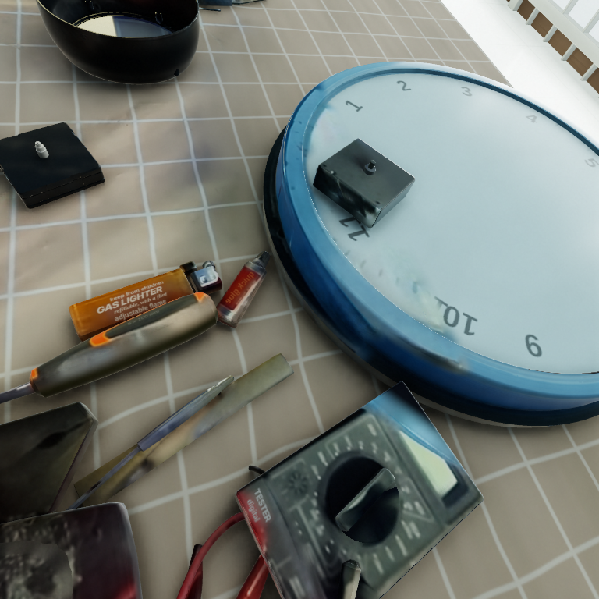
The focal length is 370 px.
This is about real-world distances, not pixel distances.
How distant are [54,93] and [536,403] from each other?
1.448 feet

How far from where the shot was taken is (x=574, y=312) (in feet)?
0.833

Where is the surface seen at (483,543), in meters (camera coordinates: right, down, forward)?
(0.107, 0.142, 0.214)

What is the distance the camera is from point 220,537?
0.624 ft

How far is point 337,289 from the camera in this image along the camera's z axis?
230mm

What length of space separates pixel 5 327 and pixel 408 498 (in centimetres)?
24.8

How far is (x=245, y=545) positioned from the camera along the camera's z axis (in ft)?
0.626

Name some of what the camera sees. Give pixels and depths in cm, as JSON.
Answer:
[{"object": "black square clock movement", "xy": [67, 165], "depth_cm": 26.4}, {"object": "black multimeter", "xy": [364, 483], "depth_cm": 19.0}, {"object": "screwdriver", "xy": [158, 323], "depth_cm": 21.0}]

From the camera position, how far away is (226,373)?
23.1cm

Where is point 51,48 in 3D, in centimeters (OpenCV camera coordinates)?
(-23.2, -23.5, 34.4)

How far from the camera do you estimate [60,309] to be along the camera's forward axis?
0.754 feet

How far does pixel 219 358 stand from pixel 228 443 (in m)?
0.052

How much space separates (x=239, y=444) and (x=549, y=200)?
31.2 centimetres

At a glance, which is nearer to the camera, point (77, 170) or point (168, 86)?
point (77, 170)

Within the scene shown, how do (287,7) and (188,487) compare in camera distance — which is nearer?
(188,487)

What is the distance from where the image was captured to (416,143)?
310 millimetres

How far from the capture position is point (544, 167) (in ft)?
1.088

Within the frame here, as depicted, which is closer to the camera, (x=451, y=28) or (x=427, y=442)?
(x=427, y=442)
